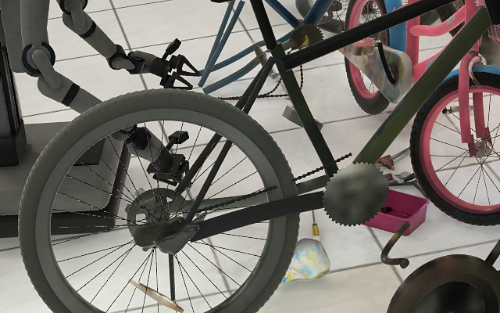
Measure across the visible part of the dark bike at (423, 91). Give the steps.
Real size ≈ 4.9 cm
Edges: (414, 83), (429, 96)
Size in the image = √((429 - 414)² + (96 - 83)²) = 20 px
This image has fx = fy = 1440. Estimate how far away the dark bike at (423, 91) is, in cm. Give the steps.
Depth = focal length × real size / size in the image = 1440 × 4.9 / 20 = 352.8 cm
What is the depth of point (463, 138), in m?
3.988
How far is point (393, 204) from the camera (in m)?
4.171
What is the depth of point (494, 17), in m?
3.542
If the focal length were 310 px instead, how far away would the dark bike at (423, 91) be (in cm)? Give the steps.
Depth = focal length × real size / size in the image = 310 × 4.9 / 20 = 76.0 cm
